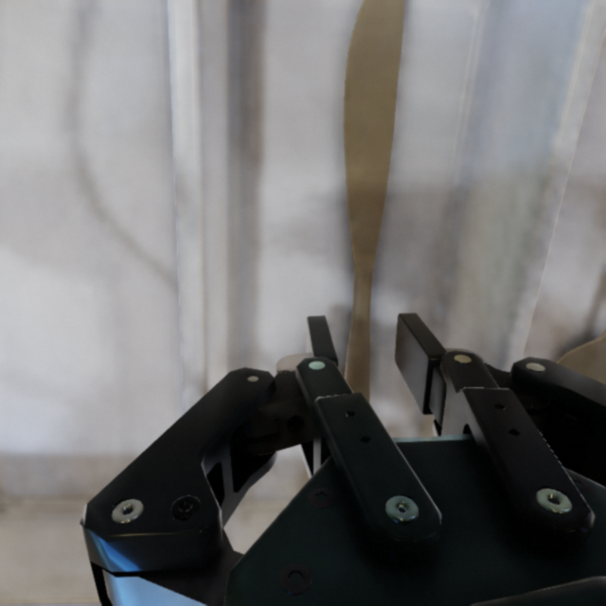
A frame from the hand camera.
Determine the displacement, expressed in the gripper frame, that brings the fingertips to the silver knife at (366, 194). [cm]
Answer:
About 0.5 centimetres to the right, 5.2 centimetres up and 2.7 centimetres forward.
how much further forward from fingertips to the surface at (4, 425)
[cm]
Answer:
Approx. 2.9 centimetres.
How far must you still advance to be level with the surface at (71, 292) in cm?
Answer:
3.0 centimetres or so.
